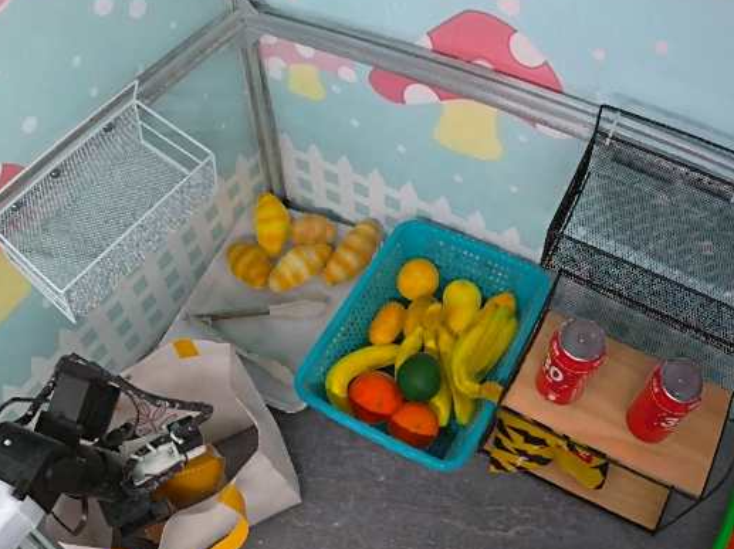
Can you tell how far the black wire mesh basket at x=547, y=246 is from the camera (centimetres)? 67.8
What's the depth to the white wire mesh basket at x=56, y=170 (centimetres)? 69.7
closer to camera: the white cloth bag at x=212, y=372 or the yellow striped bread at x=270, y=210? white cloth bag
Between the surface at x=247, y=226 and the black wire shelf at x=611, y=390, which is at greater depth? surface at x=247, y=226
